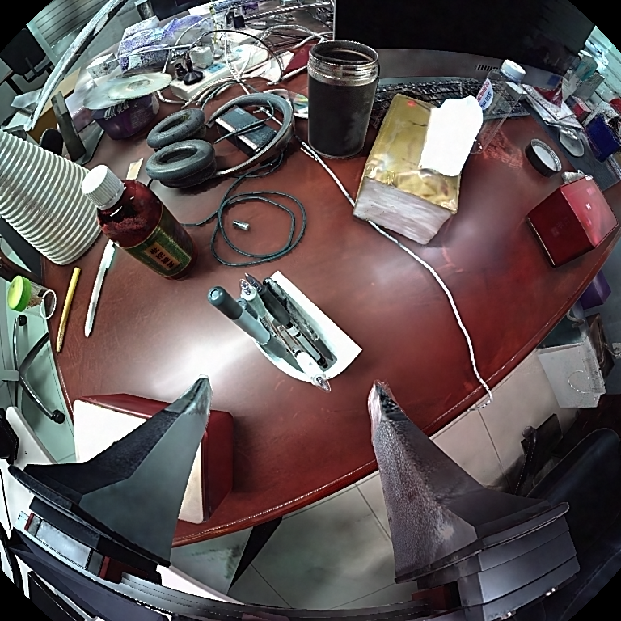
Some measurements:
Between the point at (473, 388) and the purple tub at (107, 102), the distance is 26 inches.
Looking at the red box at (580, 226) and the purple tub at (107, 102), the camera sits closer to the red box.
Of the two, the black thermos at (330, 67) and the gold tissue pack at (404, 125), the one nearest the camera is the black thermos.
The depth at the point at (235, 401) is 11 inches.
